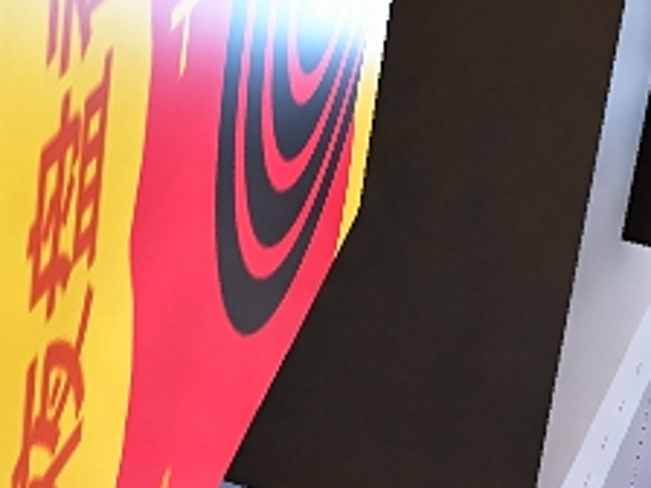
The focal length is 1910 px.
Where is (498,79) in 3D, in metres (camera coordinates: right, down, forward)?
(0.024, -0.023, 0.272)

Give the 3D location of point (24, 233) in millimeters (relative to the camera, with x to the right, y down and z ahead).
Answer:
(-16, -1, 101)

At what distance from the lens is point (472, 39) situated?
27.1cm

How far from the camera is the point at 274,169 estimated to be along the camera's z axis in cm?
17.1

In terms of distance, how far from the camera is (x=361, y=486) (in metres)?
0.31

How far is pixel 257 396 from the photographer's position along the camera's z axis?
0.617 feet

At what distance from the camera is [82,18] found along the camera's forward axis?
10.3cm

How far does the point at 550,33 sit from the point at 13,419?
172mm

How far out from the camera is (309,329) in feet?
0.98

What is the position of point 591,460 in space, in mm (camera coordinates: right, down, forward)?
(184, 150, 1340)

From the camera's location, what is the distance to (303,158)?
18.5 centimetres

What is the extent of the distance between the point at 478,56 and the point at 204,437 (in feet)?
0.39

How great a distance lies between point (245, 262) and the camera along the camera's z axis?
6.55 inches

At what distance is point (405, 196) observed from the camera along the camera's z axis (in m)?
0.28

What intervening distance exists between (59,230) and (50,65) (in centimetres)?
1.2
